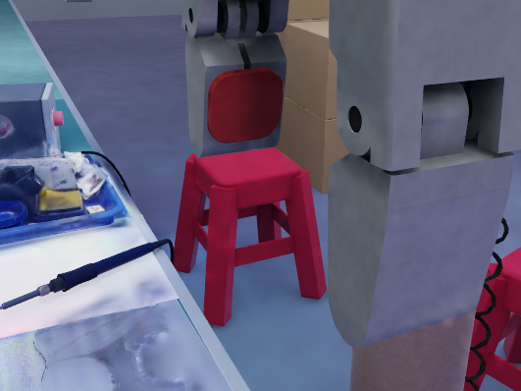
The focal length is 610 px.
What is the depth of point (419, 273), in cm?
14.2
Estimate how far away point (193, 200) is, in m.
2.008
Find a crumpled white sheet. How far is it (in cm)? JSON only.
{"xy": [87, 181], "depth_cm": 96.5}
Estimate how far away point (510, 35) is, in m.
0.129
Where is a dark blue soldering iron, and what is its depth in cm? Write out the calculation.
Pixel: (76, 278)
Endpoints: (4, 309), (150, 242)
Span in the image = √((150 - 4)² + (309 - 242)²) = 161 px
Actual span ≈ 19.2 cm
Depth = focal length · actual span / span in the image = 610 · 19.2 / 161 = 72.7 cm
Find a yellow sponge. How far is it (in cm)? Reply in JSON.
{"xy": [53, 199], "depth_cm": 90.9}
